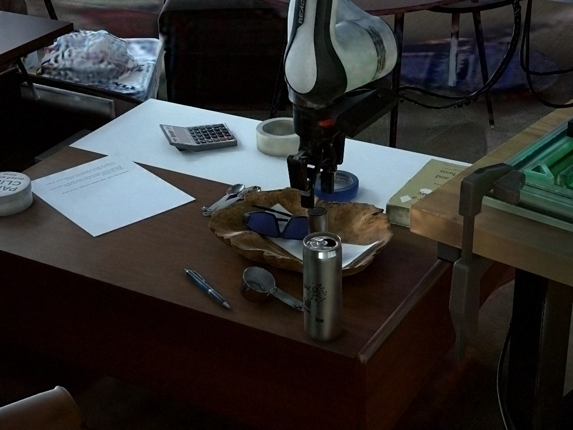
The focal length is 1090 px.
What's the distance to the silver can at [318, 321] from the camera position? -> 1.58 meters
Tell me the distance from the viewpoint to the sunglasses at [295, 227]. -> 1.84 meters
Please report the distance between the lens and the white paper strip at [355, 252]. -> 1.79 meters
